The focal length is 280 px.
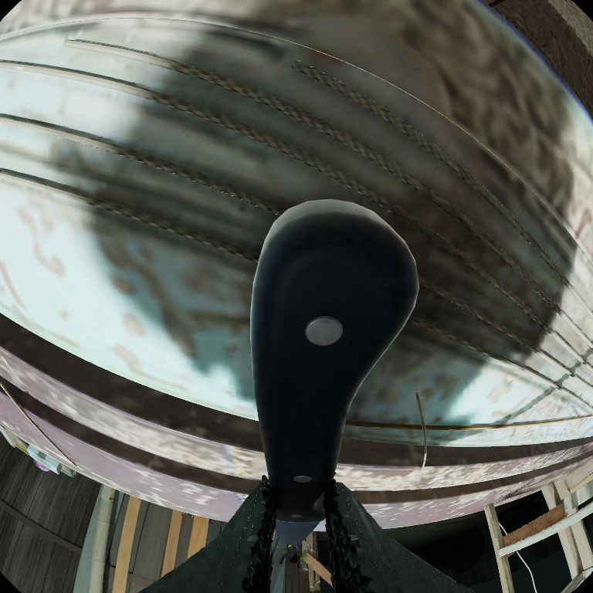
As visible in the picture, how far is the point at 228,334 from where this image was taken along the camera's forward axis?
0.065 m

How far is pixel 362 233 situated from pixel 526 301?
6.8 cm

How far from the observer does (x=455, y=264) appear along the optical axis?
55 mm

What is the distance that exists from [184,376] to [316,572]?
1.952 m

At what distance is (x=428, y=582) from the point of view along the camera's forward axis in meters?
0.024

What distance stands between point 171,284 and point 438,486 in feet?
0.708

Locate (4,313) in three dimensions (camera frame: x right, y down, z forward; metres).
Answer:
(-0.111, 0.007, 0.064)

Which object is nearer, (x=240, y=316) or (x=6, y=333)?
(x=240, y=316)

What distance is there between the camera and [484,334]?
66 millimetres

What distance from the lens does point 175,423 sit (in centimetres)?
10.7

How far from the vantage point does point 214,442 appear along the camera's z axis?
10.7 cm

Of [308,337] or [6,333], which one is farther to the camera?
[6,333]

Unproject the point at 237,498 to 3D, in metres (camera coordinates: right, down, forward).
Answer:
(-0.033, 0.112, 0.124)

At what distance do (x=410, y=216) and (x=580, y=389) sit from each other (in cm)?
15.7

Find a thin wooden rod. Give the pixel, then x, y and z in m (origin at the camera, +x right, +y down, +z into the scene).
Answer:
(510, 426), at (0.101, 0.062, 0.094)

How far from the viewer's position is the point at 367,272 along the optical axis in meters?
0.028

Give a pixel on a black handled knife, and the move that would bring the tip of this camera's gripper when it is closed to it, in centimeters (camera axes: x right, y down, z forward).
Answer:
[339, 326], offset (0.3, -5.9, -4.3)

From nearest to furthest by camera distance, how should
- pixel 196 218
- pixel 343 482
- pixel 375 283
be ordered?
pixel 375 283 < pixel 196 218 < pixel 343 482

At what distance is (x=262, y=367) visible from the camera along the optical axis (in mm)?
35
